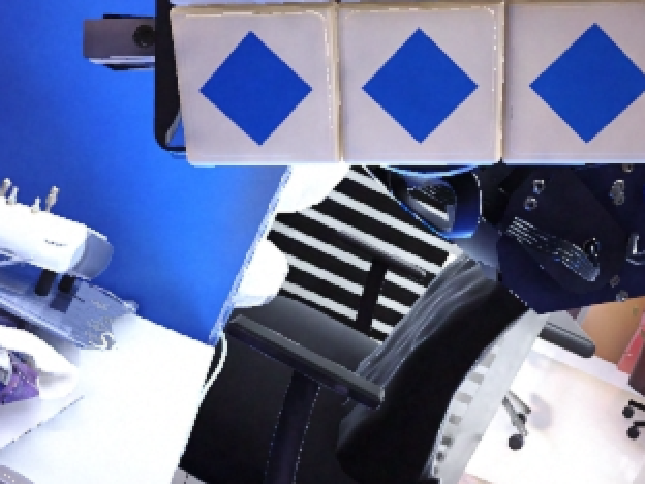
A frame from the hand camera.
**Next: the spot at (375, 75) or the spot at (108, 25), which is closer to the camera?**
The spot at (375, 75)

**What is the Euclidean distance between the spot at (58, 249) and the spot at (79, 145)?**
17.6 cm

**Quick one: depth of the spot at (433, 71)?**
9.1 cm

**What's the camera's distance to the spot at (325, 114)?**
9.5 cm

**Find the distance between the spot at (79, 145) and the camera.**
76.9 cm

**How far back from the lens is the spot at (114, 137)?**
76.7 cm

